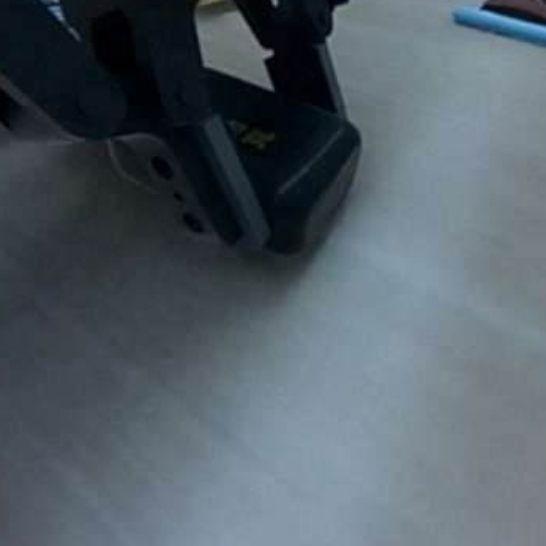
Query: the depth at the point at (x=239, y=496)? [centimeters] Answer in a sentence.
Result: Along the camera's viewing axis, the point at (x=239, y=496) is 8.9 centimeters out.
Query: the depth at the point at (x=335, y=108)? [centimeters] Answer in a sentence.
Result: Along the camera's viewing axis, the point at (x=335, y=108) is 11.3 centimeters out.
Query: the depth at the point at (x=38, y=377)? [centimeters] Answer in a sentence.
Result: Along the camera's viewing axis, the point at (x=38, y=377) is 10.1 centimeters out.
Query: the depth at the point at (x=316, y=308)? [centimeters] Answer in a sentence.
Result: Along the camera's viewing axis, the point at (x=316, y=308) is 10.8 centimeters out.
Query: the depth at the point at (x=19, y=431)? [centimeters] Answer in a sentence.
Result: Along the camera's viewing axis, the point at (x=19, y=431) is 9.6 centimeters out.
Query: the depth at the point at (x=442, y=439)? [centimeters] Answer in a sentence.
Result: Along the camera's viewing axis, the point at (x=442, y=439) is 9.1 centimeters out.
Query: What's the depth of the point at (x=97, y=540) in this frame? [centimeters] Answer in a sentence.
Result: The distance from the camera to the point at (x=97, y=540) comes out to 8.7 centimeters.
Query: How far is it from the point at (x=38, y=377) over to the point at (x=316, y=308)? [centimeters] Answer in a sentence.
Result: In the real scene, the point at (x=38, y=377) and the point at (x=316, y=308) are separated by 6.4 centimeters, point to point.
